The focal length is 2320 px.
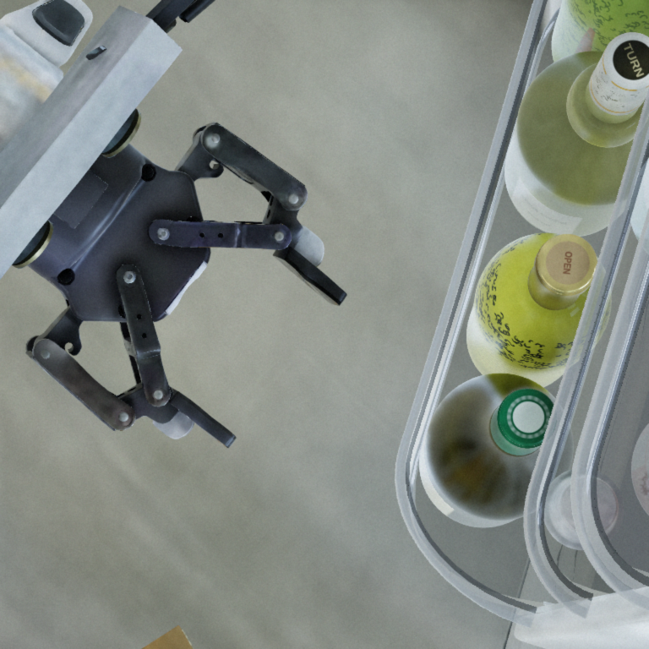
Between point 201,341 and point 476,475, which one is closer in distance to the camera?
point 476,475

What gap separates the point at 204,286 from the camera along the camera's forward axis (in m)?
2.017

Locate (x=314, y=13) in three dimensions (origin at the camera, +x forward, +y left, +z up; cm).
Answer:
(205.1, 0.9, 27.6)

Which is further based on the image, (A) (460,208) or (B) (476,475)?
(A) (460,208)

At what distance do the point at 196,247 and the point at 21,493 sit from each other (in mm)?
939

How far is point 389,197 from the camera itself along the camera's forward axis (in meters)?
2.030

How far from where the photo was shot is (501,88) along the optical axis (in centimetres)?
204.5

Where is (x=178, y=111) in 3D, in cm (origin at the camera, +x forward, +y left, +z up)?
(203.7, 12.8, 18.7)

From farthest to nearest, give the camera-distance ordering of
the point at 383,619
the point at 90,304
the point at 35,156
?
1. the point at 383,619
2. the point at 90,304
3. the point at 35,156

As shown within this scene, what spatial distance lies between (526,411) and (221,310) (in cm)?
95.4

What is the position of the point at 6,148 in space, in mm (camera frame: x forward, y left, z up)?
(1000, 137, 76)

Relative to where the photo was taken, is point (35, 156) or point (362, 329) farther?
point (362, 329)

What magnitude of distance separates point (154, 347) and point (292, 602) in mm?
928

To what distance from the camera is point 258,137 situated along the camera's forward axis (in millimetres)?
2035

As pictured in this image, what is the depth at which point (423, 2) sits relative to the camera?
205.4 cm

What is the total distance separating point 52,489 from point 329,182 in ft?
1.179

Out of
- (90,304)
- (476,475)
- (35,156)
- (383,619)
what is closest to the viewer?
(35,156)

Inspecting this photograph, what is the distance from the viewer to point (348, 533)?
1.990 m

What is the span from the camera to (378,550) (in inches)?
78.29

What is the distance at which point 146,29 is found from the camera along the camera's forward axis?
98.7cm

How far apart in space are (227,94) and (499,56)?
24.3 centimetres

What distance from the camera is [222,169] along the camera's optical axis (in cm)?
109.4

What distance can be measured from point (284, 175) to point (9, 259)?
0.165 meters
